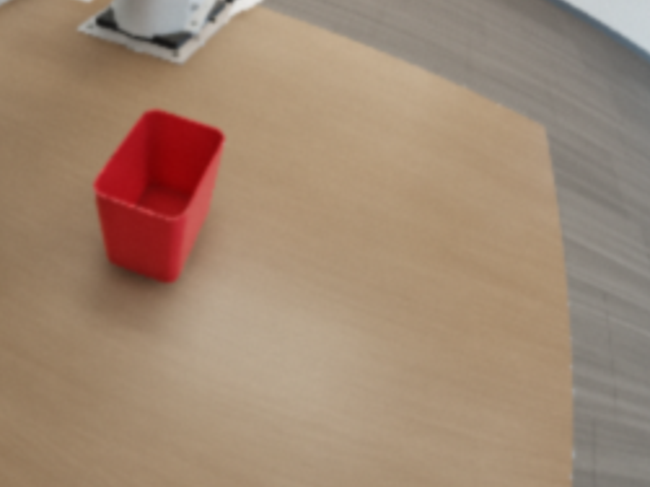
Is the surface at (384, 278) less than 100 centimetres from the camera?
Answer: yes
How do the surface at (345, 395) and the red tub at (169, 187) compare, which is closer to the camera?
Answer: When the surface at (345, 395) and the red tub at (169, 187) are compared by distance to the camera, the closer is the surface at (345, 395).
What's the depth of the surface at (550, 325) in this frame?
Answer: The camera sees the surface at (550, 325) at a depth of 62.5 centimetres.
depth of the surface at (125, 439)
Answer: The surface at (125, 439) has a depth from the camera of 39.7 centimetres.
What's the depth to the surface at (516, 229)?
Answer: From the lens, the surface at (516, 229) is about 72.5 centimetres away.
For this image, determine the depth of the surface at (94, 123).
Answer: The z-distance from the camera to the surface at (94, 123) is 60.9 centimetres.
Measure how far the red tub at (169, 187) and the surface at (516, 229) are from each other.
Answer: Between the red tub at (169, 187) and the surface at (516, 229), the distance is 51.6 centimetres.
How far off is the surface at (71, 444) from whoever took this picture?
Answer: The surface at (71, 444) lies at roughly 37.6 centimetres from the camera.
